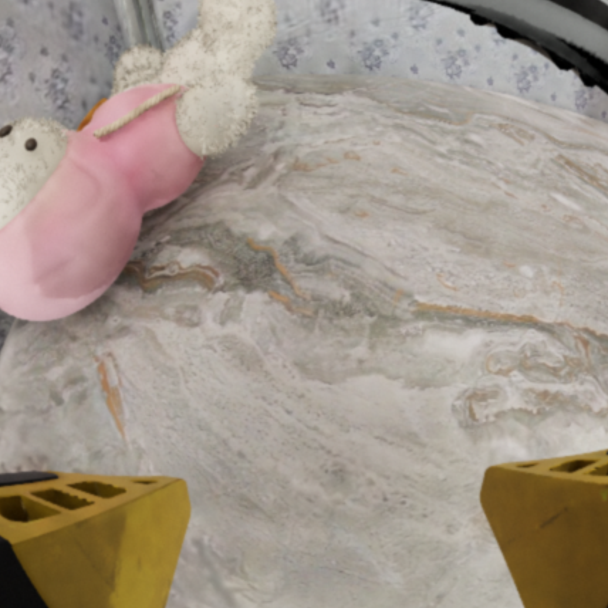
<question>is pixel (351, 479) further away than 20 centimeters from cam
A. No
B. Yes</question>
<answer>A.</answer>
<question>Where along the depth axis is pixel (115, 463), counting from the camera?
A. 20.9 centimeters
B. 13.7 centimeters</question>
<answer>B.</answer>
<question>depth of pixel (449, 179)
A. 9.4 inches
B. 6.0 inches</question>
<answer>A.</answer>
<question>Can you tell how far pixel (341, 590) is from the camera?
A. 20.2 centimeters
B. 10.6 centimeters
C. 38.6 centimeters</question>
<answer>B.</answer>
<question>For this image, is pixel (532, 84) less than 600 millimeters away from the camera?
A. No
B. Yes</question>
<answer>B.</answer>
